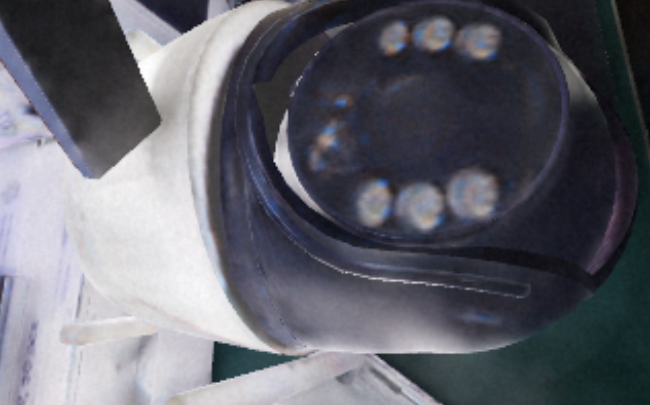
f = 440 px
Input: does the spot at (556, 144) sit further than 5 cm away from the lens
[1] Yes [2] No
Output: 1
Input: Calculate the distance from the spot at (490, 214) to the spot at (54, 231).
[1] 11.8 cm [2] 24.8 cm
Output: 2
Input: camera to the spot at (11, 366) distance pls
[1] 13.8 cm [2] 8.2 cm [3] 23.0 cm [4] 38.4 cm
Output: 3
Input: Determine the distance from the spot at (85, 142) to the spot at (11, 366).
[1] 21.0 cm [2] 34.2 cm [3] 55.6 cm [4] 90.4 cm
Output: 1
